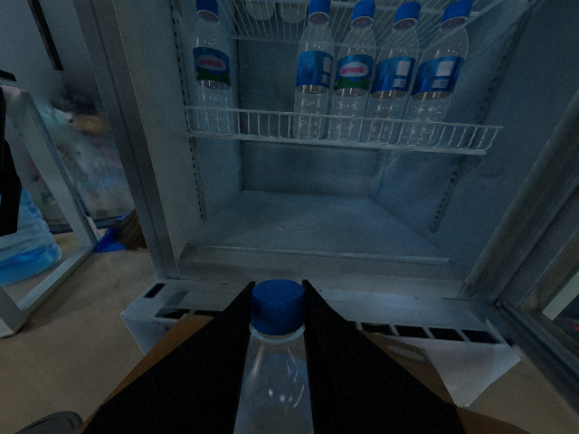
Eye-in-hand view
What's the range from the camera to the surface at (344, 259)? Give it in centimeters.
~33.4 centimeters.

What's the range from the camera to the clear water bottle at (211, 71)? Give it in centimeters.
~26.6 centimeters.

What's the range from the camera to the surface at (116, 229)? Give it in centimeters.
~104.8 centimeters.

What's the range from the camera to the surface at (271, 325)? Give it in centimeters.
~8.3 centimeters.

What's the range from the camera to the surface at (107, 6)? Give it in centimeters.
~18.5 centimeters.

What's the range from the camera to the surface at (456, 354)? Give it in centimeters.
~26.8 centimeters.

